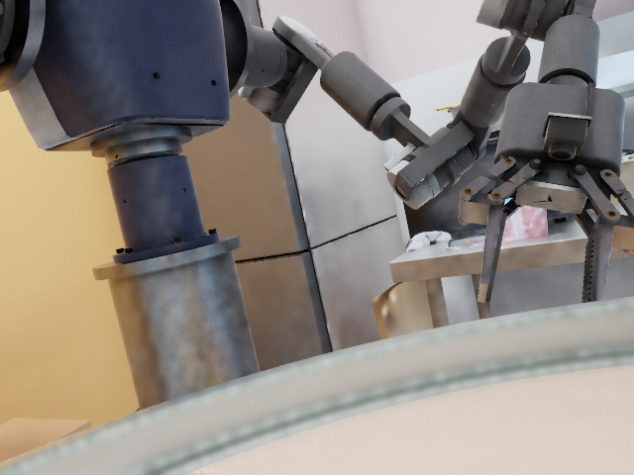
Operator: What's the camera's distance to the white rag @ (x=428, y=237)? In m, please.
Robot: 1.524
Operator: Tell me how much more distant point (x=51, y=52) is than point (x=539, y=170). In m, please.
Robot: 0.173
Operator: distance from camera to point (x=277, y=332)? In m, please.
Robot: 1.475
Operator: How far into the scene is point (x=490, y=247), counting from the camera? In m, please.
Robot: 0.347
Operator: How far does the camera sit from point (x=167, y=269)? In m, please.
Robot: 0.617
